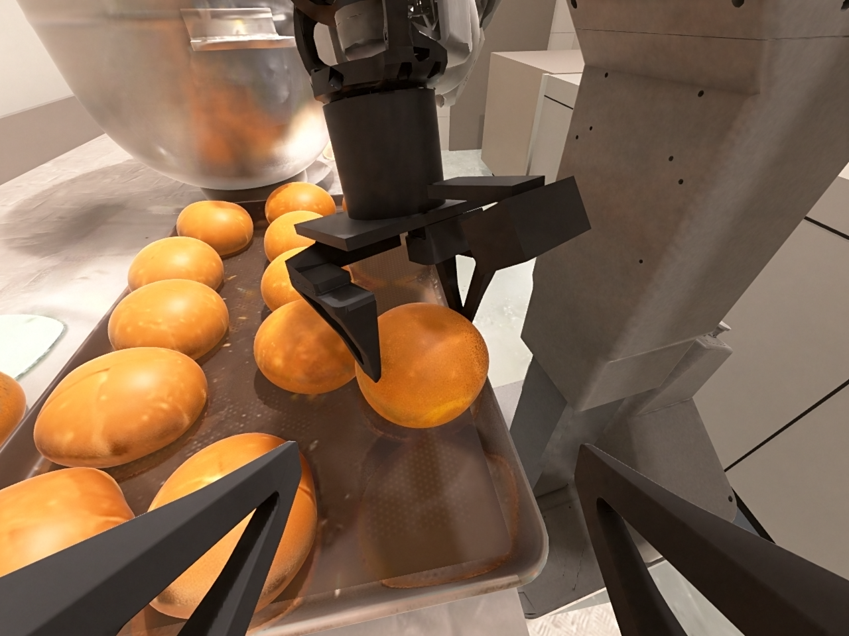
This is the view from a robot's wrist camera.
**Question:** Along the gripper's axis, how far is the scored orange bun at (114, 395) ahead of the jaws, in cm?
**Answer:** 10.6 cm from the fingertips.

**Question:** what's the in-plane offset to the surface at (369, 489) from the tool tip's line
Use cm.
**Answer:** 5.0 cm left and 12.5 cm down, roughly.

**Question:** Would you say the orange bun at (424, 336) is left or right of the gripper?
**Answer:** Left.

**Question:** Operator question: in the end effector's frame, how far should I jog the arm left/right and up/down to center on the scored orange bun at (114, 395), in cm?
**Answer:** Move the gripper 22.9 cm left and 5.4 cm down.

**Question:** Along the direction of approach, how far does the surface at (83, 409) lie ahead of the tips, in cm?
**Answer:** About 9.6 cm, forward only.

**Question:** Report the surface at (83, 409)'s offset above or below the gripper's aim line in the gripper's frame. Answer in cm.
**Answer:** The TCP, moving up or down in the gripper's own frame to center on the surface at (83, 409), needs to go 5.9 cm down.

